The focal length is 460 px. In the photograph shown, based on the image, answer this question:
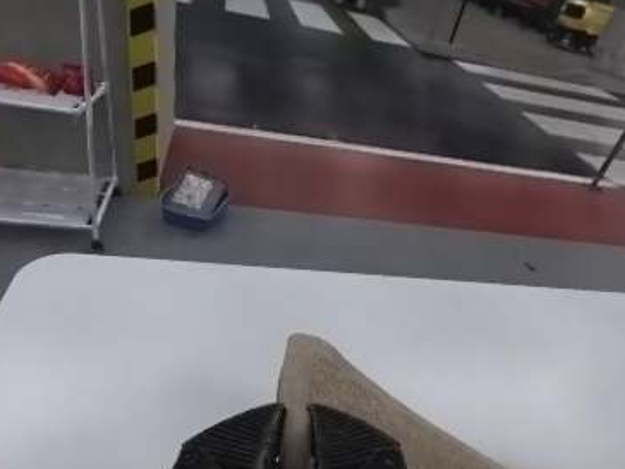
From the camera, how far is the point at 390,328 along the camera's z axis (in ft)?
1.38

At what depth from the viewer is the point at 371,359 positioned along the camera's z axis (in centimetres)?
38.2

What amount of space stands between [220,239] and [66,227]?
550 millimetres

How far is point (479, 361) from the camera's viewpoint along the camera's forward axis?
0.41 meters

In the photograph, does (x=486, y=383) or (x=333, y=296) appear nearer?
(x=486, y=383)

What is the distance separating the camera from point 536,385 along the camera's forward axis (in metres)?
0.39

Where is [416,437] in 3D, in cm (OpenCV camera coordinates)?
(6.0, 11.8, 25.5)

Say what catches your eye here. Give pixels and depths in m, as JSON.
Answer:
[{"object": "rack", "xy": [57, 208], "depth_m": 1.698}, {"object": "snack bag", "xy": [28, 74], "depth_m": 1.530}, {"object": "blue bin", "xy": [198, 193], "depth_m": 1.933}]

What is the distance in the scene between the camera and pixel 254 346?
0.37 metres

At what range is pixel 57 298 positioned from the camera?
0.37 meters

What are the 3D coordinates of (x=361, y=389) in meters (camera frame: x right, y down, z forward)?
(0.028, 0.089, 0.255)

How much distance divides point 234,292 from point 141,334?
0.09m

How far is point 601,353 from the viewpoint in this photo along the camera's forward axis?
0.45 metres

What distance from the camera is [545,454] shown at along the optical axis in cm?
33.4

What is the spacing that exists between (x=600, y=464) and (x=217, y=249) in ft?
5.23

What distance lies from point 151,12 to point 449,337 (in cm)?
164.9

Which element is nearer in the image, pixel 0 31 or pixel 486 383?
pixel 486 383
